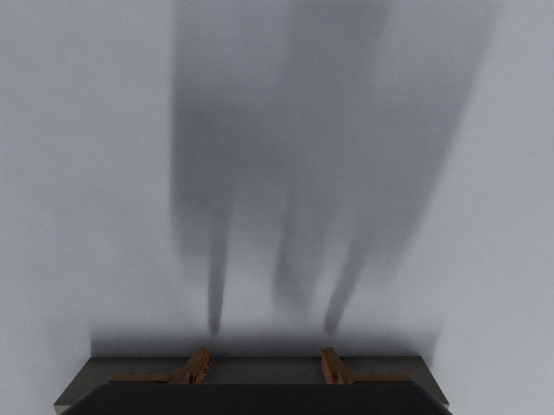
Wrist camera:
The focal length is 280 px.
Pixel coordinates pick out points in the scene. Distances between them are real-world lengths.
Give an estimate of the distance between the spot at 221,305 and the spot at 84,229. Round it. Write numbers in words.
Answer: ten centimetres
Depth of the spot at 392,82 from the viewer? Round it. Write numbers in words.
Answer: fifteen centimetres
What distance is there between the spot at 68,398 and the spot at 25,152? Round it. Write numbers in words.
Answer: fifteen centimetres
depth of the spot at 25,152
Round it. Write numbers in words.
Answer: sixteen centimetres
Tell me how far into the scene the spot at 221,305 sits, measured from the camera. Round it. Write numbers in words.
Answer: nineteen centimetres
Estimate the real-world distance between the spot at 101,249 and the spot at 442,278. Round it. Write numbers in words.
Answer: twenty-two centimetres
